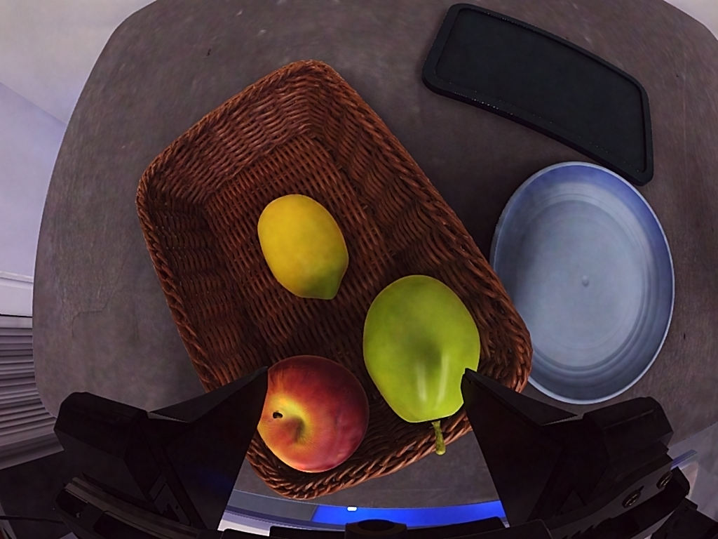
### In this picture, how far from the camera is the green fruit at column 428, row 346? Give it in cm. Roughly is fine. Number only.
14

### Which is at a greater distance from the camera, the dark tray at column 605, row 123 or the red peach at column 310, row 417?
dark tray

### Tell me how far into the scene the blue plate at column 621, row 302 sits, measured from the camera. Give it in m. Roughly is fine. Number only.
0.21

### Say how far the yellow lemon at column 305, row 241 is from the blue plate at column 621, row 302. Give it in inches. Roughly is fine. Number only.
11

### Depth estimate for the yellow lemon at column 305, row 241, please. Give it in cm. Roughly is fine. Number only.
18

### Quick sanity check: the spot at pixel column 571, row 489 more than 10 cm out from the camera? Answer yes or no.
No.

